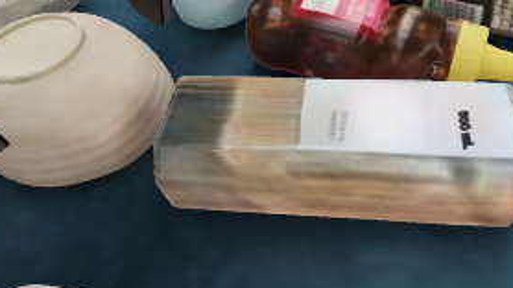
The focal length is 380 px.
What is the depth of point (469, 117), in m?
0.17
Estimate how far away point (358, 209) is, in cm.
17.2
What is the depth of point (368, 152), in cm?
15.8
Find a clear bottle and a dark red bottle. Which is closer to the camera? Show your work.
Clear bottle: at (399, 163), depth ≈ 15.7 cm
Dark red bottle: at (416, 41), depth ≈ 21.2 cm
Comparison: 15.7 < 21.2
Closer: clear bottle
